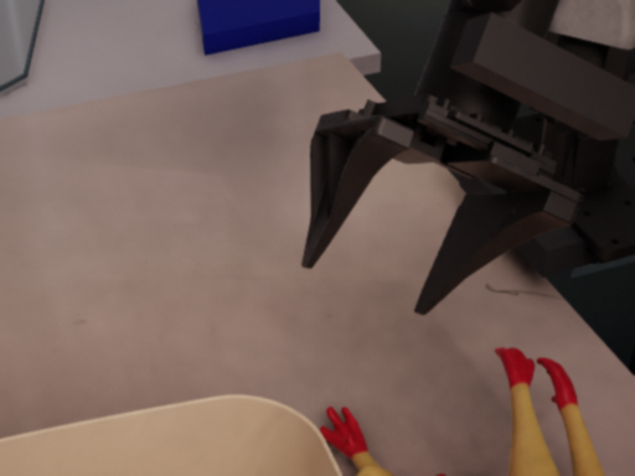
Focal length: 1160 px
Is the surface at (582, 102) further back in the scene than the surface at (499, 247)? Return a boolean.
false
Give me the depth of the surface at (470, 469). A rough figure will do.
0.81 m
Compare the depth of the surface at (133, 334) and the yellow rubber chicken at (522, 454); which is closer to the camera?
the yellow rubber chicken at (522, 454)
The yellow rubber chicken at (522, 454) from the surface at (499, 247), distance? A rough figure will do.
0.14 m
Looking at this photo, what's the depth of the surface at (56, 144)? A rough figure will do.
1.13 m
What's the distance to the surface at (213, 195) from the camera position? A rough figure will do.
1.07 m
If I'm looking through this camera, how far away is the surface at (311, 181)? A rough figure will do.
0.67 m
